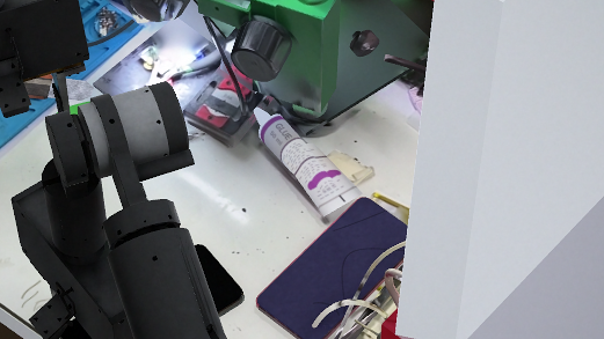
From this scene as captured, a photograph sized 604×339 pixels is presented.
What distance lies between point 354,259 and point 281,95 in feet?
0.607

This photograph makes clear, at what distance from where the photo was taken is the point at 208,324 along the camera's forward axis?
4.604 feet

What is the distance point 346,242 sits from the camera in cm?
177.4

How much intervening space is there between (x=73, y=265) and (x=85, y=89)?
360 mm

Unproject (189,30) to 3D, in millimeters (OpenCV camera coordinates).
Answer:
(-116, -143, 1932)

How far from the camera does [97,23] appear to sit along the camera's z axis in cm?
193.7

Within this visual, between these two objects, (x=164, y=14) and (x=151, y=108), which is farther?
(x=164, y=14)

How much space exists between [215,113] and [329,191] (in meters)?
0.147

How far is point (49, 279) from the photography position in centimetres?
163.9

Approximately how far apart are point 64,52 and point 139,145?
0.860ft

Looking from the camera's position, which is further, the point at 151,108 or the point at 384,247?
the point at 384,247

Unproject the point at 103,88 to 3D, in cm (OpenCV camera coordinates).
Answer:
(-19.9, -8.2, 188.9)

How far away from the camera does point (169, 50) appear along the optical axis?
191.7cm

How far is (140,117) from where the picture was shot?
4.741ft

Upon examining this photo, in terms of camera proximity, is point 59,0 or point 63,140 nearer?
point 63,140

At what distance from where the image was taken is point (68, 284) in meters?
1.587

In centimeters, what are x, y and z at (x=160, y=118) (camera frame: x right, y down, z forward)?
(-10.9, -3.9, 144.7)

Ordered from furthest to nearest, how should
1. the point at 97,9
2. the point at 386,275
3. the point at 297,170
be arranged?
the point at 97,9 → the point at 297,170 → the point at 386,275

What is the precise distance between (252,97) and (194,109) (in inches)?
2.32

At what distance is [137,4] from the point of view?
1711 mm

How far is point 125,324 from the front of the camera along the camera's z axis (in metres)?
1.548

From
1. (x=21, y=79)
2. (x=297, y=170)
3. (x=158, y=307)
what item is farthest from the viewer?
(x=297, y=170)

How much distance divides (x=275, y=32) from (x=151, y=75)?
0.693 feet
